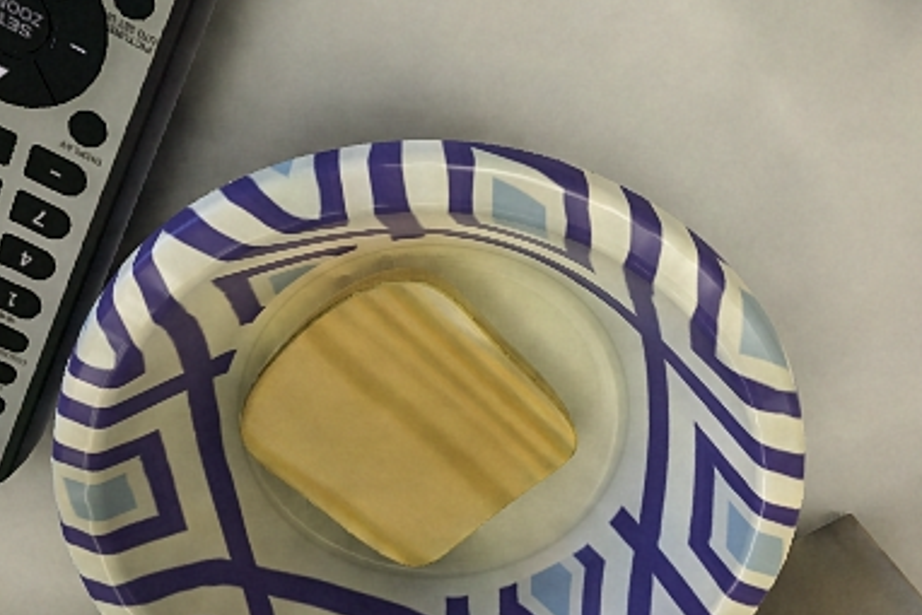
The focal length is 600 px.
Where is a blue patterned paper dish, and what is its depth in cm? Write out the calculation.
Location: (681, 350)
Endpoints: (53, 452), (805, 452)
Apparent span = 805 - 53 = 752 px
Real span ≈ 14.3 cm
Depth = focal length · real span / apparent span = 600 · 14.3 / 752 = 11.4 cm
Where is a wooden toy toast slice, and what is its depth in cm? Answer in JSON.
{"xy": [351, 406], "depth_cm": 14.2}
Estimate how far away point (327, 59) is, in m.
0.126
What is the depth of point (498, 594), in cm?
16.2
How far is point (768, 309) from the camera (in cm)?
14.5
